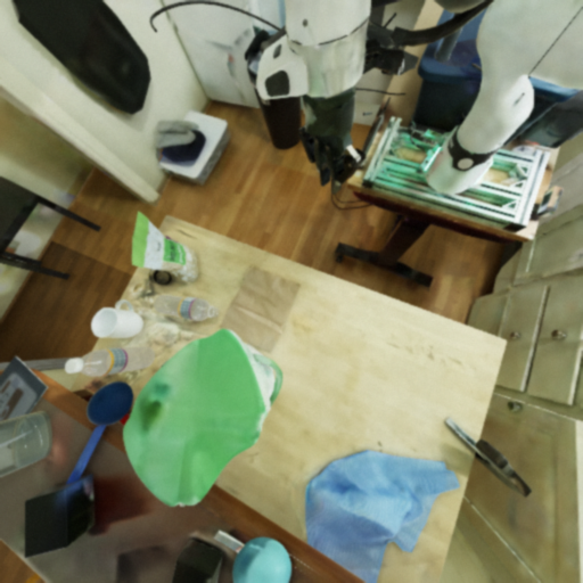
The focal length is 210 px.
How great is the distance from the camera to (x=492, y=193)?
0.671m

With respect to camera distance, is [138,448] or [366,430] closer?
[138,448]

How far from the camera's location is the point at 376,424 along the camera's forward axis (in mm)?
520

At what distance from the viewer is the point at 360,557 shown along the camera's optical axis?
1.532 feet

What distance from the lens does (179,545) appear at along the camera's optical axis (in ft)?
1.262

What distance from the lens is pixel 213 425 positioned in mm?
346

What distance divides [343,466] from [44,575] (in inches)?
24.09

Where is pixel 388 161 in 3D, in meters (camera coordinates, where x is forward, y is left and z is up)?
(0.754, -0.344, 0.460)

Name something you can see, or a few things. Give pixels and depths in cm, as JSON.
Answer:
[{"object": "blue cloth", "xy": [384, 495], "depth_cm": 45.9}, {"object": "clear bottle", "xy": [174, 304], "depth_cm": 59.7}, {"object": "kitchen drawer", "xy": [524, 311], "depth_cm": 94.3}, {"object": "water bottle", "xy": [113, 361], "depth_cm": 50.6}]

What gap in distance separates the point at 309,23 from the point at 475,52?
2.606 ft

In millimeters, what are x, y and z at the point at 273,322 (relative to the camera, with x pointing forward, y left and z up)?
(600, 50, -88)

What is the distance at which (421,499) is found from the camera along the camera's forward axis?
0.467 meters

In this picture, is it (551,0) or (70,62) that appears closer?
(551,0)

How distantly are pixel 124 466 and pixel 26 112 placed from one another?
1.831 m

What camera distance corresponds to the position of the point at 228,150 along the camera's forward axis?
1.911 m

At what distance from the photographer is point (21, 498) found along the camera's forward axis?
444 millimetres

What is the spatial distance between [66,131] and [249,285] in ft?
5.213
